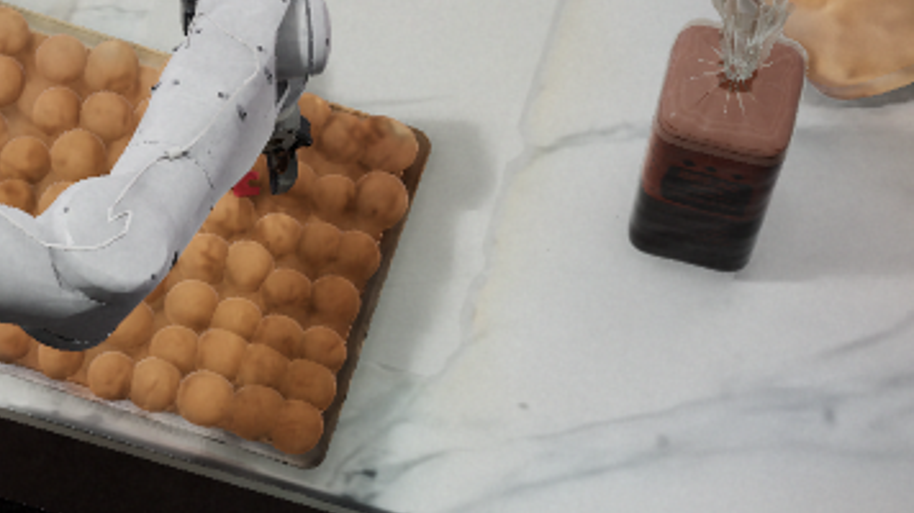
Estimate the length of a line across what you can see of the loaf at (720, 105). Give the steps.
Real span ≈ 11.4 cm
Edge pixels: (659, 91), (795, 124)
Apparent span = √((795 - 659)² + (124 - 91)²) = 140 px
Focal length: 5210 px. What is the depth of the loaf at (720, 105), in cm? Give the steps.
Depth = focal length · real span / apparent span = 5210 · 11.4 / 140 = 424.2 cm
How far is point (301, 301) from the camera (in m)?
4.403
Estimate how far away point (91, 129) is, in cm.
445.8
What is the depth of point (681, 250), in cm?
441.9
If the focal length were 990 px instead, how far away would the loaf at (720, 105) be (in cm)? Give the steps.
Depth = focal length · real span / apparent span = 990 · 11.4 / 140 = 80.6 cm
